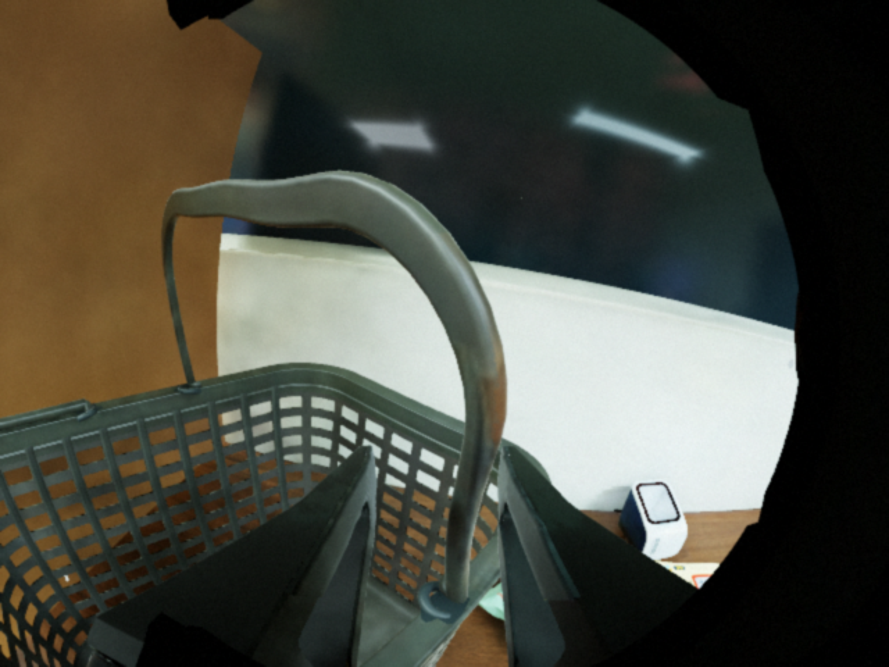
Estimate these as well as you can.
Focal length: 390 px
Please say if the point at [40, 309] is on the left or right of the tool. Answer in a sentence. In this image, the point at [40, 309] sits on the gripper's left.
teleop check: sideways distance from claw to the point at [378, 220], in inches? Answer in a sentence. Compared with the fingertips, the point at [378, 220] sits off to the side by 0.6 inches to the left.
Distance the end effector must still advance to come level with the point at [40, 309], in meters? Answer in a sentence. Moving straight along its axis, the tool tip reaches the level of the point at [40, 309] after 0.145 meters.
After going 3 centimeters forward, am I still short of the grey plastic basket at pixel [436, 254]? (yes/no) no
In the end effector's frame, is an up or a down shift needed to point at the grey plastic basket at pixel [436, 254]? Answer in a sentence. For pointing at the grey plastic basket at pixel [436, 254], the required vertical shift in the end effector's frame is up.
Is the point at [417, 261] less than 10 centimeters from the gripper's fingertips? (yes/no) yes
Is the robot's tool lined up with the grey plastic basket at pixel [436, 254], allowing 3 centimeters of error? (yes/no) no
